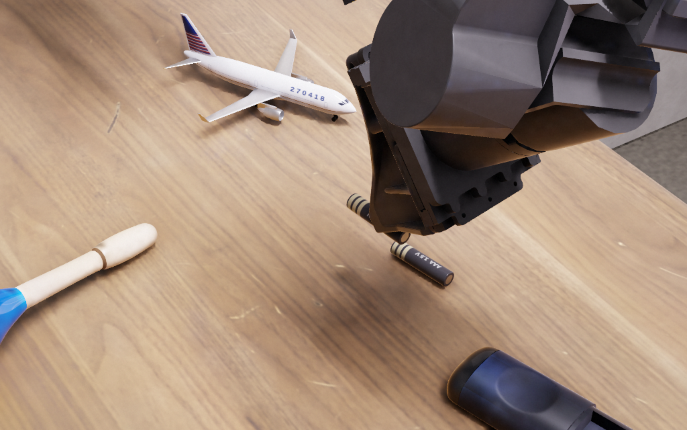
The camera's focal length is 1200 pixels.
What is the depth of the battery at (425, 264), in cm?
77.1
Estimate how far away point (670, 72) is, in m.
2.240
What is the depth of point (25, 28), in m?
0.952
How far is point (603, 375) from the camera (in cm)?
67.1
